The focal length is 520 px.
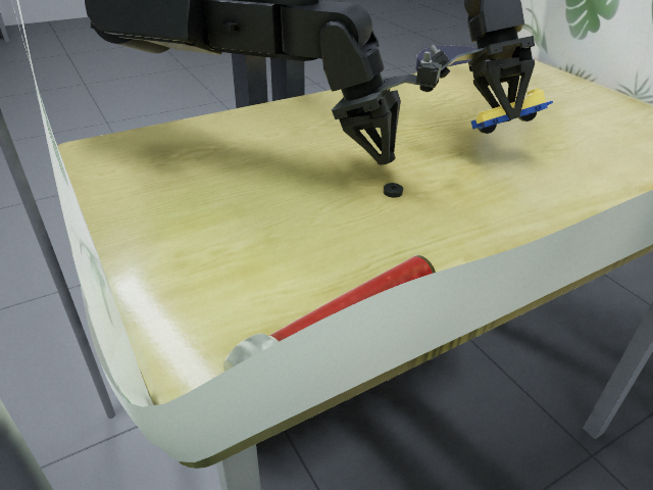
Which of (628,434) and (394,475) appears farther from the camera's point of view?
(628,434)

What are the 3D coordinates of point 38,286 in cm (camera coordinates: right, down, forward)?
(-91.3, 13.1, 165.3)

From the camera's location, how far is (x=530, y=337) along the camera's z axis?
1523 mm

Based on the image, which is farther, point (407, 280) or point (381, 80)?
point (381, 80)

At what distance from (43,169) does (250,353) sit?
2183 millimetres

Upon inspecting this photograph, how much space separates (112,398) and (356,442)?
0.626 metres

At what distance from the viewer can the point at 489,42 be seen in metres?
0.737

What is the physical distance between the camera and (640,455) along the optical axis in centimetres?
123.1

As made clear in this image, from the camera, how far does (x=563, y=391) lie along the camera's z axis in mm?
1373

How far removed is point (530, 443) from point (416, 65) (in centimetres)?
142.3

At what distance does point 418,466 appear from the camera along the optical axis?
1199 mm

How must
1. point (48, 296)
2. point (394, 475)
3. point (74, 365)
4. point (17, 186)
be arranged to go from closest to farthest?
point (17, 186) → point (394, 475) → point (74, 365) → point (48, 296)

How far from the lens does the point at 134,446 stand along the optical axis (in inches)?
48.15

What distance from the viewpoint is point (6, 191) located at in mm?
2092

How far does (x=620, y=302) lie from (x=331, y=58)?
4.658 feet

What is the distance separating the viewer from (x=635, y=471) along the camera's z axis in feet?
3.938

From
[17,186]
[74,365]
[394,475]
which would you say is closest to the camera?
[17,186]

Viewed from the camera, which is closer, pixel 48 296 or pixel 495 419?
pixel 495 419

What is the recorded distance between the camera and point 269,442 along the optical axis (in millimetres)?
1239

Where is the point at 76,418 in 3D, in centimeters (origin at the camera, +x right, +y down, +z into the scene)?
(-61.5, 42.4, 128.0)

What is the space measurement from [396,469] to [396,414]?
144mm

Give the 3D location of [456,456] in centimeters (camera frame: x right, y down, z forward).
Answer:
(30.4, 49.5, 121.9)

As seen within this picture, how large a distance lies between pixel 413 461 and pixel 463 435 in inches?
5.84
